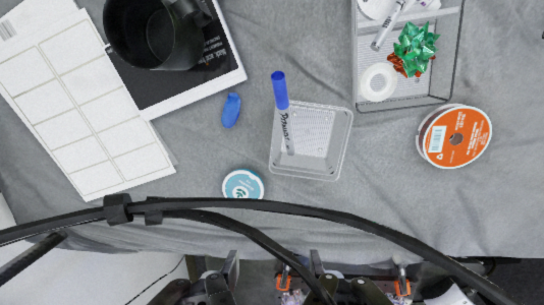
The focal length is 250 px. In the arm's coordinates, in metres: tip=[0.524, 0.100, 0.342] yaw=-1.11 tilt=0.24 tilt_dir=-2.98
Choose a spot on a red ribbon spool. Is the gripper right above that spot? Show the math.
Red ribbon spool: pixel (433, 143)
Spot straight below the gripper: (288, 159)
Gap right in the picture ≈ 0.232 m
Gap up in the picture ≈ 0.040 m
Picture right, in the arm's axes = (cos(yaw), sin(yaw)) = (cos(-1.11), sin(-1.11)) = (0.445, -0.896)
Picture up, in the arm's axes = (-sin(yaw), cos(yaw)) = (0.896, 0.445)
Move = gap right × picture right + gap up × picture up = 0.232 × (0.445, -0.896) + 0.040 × (0.896, 0.445) = (0.139, -0.190) m
Target = tip + move = (0.524, 0.100) + (0.139, -0.190) = (0.663, -0.090) m
Distance to move = √(0.139² + (-0.190)²) = 0.235 m
Lined up (within 0.02 m)? 0.235 ≥ 0.02, so no
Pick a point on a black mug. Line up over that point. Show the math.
Black mug: pixel (174, 45)
Spot straight below the gripper: (288, 159)
Gap right in the picture ≈ -0.123 m
Gap up in the picture ≈ 0.170 m
Picture right, in the arm's axes = (cos(yaw), sin(yaw)) = (cos(-1.11), sin(-1.11)) = (0.445, -0.896)
Picture up, in the arm's axes = (-sin(yaw), cos(yaw)) = (0.896, 0.445)
Move = gap right × picture right + gap up × picture up = -0.123 × (0.445, -0.896) + 0.170 × (0.896, 0.445) = (0.098, 0.186) m
Target = tip + move = (0.524, 0.100) + (0.098, 0.186) = (0.622, 0.286) m
Distance to move = √(0.098² + 0.186²) = 0.210 m
Already lined up (within 0.02 m)? 0.210 ≥ 0.02, so no
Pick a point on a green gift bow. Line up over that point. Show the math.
Green gift bow: pixel (411, 32)
Spot straight below the gripper: (288, 159)
Gap right in the picture ≈ 0.164 m
Gap up in the picture ≈ 0.192 m
Picture right, in the arm's axes = (cos(yaw), sin(yaw)) = (cos(-1.11), sin(-1.11)) = (0.445, -0.896)
Picture up, in the arm's axes = (-sin(yaw), cos(yaw)) = (0.896, 0.445)
Move = gap right × picture right + gap up × picture up = 0.164 × (0.445, -0.896) + 0.192 × (0.896, 0.445) = (0.245, -0.062) m
Target = tip + move = (0.524, 0.100) + (0.245, -0.062) = (0.769, 0.038) m
Distance to move = √(0.245² + (-0.062)²) = 0.253 m
Already lined up (within 0.02 m)? 0.253 ≥ 0.02, so no
